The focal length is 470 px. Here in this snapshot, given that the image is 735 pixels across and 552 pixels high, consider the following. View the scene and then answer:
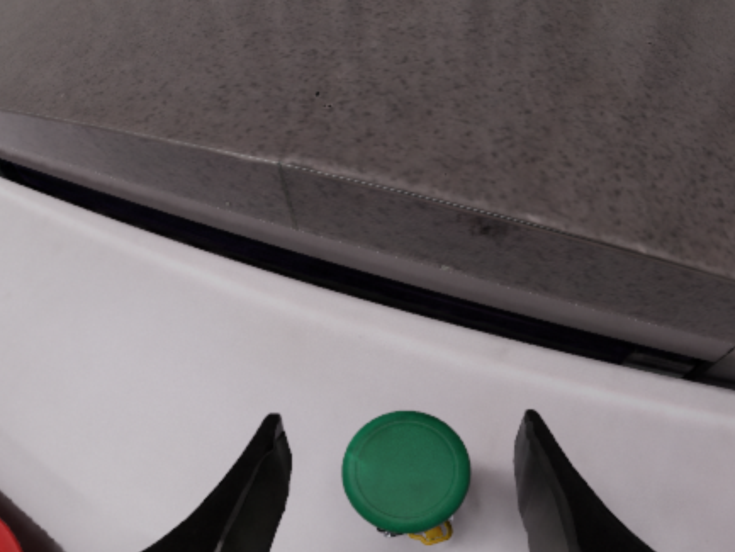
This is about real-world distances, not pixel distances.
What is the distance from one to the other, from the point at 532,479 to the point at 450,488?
0.082ft

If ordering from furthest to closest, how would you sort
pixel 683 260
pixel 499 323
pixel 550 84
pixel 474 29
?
pixel 499 323
pixel 474 29
pixel 550 84
pixel 683 260

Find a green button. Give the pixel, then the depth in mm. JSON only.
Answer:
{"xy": [392, 461], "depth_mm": 129}

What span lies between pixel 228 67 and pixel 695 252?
222 millimetres

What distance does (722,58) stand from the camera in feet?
0.686

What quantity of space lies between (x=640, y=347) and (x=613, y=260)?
0.127m

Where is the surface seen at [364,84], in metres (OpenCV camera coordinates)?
(-0.002, -0.084, 0.195)

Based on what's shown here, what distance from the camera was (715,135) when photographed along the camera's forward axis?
170 mm

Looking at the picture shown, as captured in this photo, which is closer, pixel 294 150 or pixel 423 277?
pixel 294 150

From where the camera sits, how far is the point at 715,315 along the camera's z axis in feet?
0.478

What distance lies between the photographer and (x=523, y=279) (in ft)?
0.566

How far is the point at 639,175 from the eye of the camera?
0.157 m

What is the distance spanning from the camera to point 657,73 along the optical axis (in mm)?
197

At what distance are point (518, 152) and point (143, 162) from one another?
170mm

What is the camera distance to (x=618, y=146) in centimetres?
16.6

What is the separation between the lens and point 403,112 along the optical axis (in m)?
0.182

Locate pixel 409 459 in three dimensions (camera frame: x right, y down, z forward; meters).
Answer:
(0.012, 0.053, 0.129)
